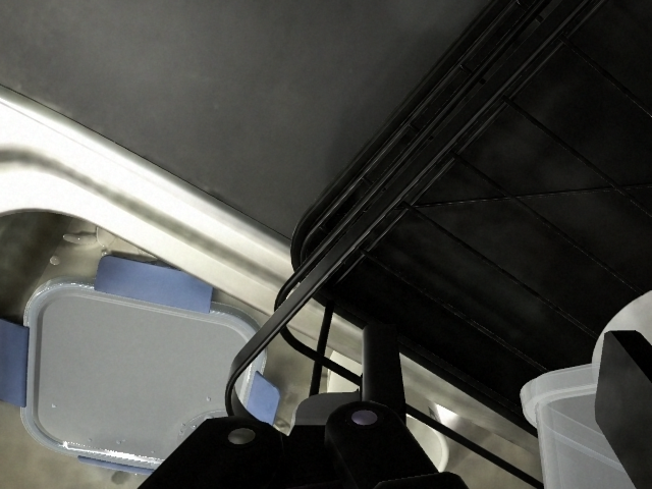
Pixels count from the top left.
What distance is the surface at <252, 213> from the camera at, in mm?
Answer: Around 353 mm.
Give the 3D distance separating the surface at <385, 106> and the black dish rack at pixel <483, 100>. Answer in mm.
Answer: It's about 136 mm.
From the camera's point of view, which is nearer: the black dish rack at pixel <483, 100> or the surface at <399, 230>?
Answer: The black dish rack at pixel <483, 100> is the nearer one.
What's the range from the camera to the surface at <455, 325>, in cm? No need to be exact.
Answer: It's about 36 cm away.
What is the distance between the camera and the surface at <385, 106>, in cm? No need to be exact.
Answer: I'd estimate 32 cm.
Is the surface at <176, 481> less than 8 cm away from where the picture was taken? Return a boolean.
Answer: false
